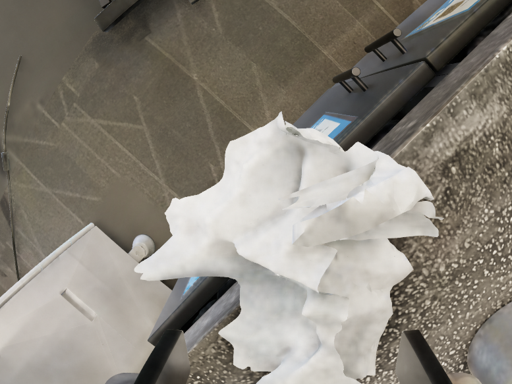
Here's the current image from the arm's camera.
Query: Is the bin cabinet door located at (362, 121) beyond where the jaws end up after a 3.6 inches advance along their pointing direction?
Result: Yes
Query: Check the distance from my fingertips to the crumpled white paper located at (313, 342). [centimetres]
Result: 2.9 centimetres.
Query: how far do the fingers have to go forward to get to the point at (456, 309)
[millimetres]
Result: 41 millimetres more.
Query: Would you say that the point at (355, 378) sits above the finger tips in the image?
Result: No.
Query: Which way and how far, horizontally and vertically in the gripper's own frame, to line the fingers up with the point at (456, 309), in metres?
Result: Move the gripper 0.096 metres right and 0.013 metres down.
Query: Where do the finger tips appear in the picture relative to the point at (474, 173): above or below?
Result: The finger tips appear below the point at (474, 173) in the picture.
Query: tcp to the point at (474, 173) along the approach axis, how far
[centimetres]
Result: 3.5 centimetres or so.
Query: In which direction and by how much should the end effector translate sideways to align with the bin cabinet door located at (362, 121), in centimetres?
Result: My estimate is 6.8 centimetres right.
